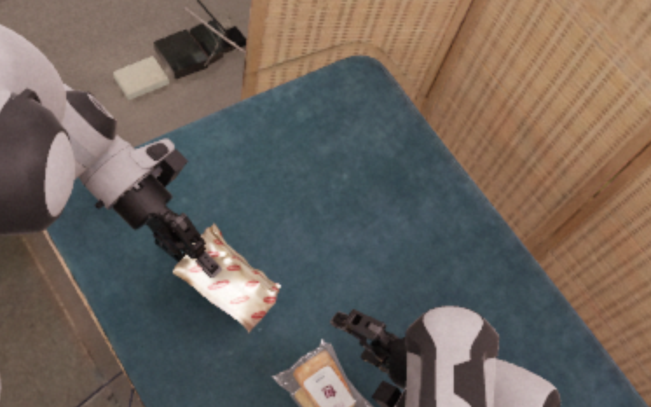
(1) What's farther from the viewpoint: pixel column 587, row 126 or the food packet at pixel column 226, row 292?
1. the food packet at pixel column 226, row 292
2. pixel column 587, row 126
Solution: 2. pixel column 587, row 126
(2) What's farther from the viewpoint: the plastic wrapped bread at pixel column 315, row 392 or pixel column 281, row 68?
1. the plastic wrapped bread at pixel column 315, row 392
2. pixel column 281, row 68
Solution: 2. pixel column 281, row 68
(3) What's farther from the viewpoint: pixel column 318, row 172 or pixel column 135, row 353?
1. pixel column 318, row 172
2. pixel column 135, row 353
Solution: 1. pixel column 318, row 172
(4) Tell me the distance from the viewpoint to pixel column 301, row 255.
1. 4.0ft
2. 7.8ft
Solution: 1. 4.0ft
